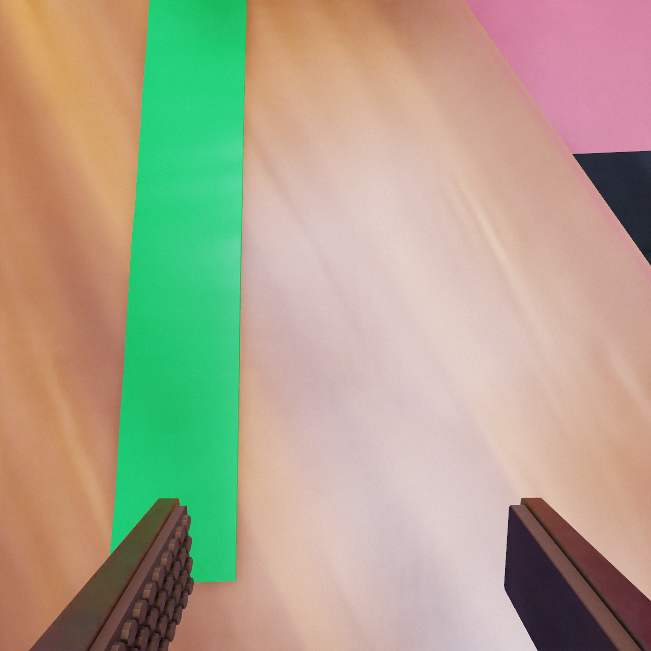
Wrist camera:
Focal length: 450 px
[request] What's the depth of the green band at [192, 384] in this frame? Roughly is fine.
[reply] 0.19 m.
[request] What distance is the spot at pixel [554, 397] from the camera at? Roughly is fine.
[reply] 0.20 m.
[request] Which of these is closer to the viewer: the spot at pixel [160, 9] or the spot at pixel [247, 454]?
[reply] The spot at pixel [247, 454].
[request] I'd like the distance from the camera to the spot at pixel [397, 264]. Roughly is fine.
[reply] 0.21 m.
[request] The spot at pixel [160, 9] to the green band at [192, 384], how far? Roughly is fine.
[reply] 0.19 m.
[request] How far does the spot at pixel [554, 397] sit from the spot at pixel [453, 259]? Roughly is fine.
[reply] 0.07 m.
